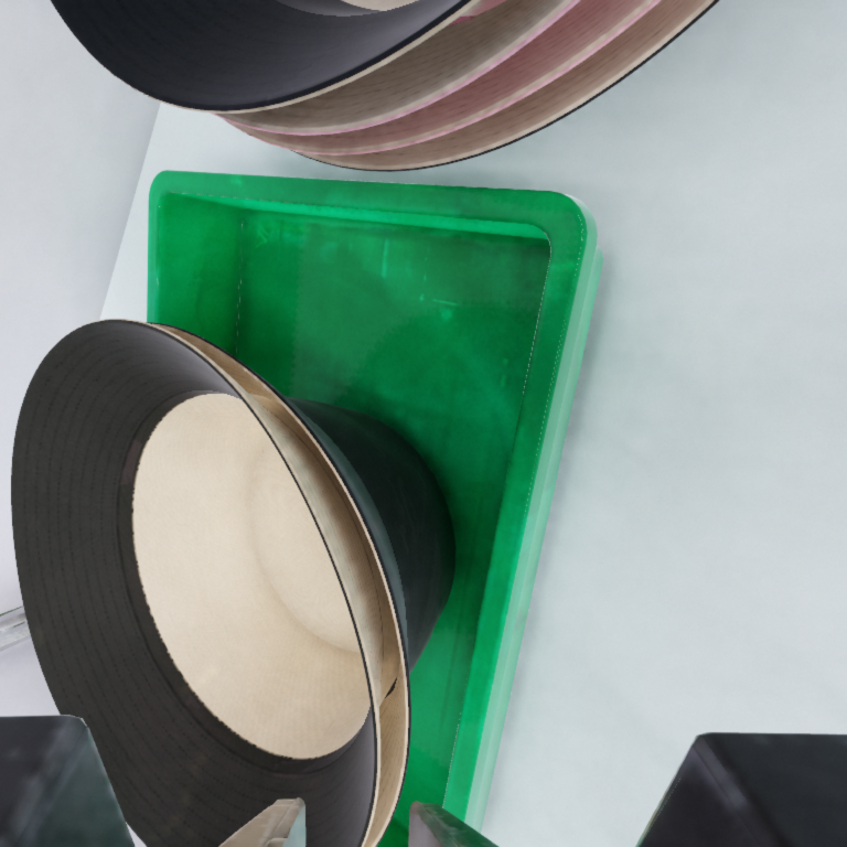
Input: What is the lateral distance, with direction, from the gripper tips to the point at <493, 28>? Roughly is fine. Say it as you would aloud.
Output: Three centimetres to the right
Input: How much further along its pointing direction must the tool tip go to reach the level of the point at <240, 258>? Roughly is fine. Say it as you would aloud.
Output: Thirty-two centimetres
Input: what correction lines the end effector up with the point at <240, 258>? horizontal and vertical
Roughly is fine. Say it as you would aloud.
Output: Seven centimetres to the left, seven centimetres up
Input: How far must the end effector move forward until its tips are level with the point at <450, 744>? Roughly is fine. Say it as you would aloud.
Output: Eighteen centimetres
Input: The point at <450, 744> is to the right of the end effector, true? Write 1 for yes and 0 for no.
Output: 1
